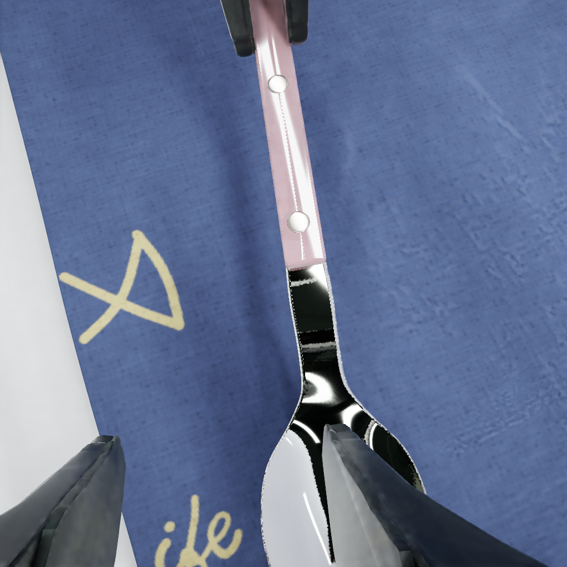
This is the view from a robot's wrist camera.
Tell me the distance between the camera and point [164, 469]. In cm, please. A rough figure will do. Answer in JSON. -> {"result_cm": 25}
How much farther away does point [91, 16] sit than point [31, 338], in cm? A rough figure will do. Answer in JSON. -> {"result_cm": 5}
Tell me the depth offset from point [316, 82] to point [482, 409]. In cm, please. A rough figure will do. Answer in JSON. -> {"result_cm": -5}
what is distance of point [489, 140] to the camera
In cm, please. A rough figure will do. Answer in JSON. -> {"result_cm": 29}
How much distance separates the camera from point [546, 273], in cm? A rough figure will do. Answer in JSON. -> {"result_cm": 27}
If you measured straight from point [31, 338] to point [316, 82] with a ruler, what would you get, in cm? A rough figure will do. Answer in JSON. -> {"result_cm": 17}
